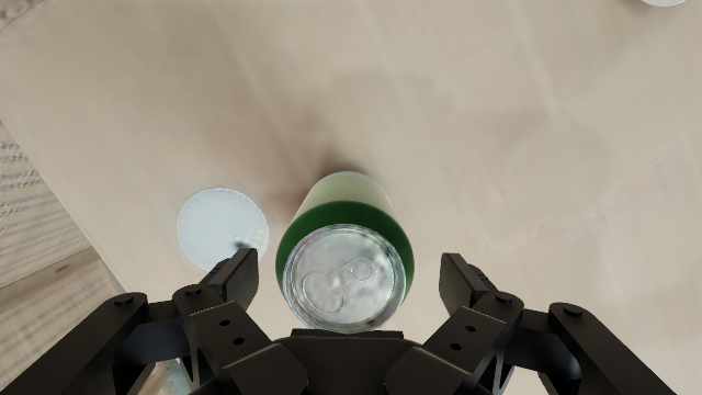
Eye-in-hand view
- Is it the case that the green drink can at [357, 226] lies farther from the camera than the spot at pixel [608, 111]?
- No.
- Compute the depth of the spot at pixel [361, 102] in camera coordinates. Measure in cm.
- Its depth is about 22.8 centimeters.
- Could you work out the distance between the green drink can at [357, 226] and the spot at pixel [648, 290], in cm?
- Roughly 28.1 centimeters in a straight line.
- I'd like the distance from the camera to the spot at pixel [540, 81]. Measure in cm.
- I'd say 22.5 centimeters.
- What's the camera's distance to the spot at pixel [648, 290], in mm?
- The camera is 261 millimeters from the spot at pixel [648, 290].
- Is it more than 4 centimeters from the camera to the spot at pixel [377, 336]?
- Yes.
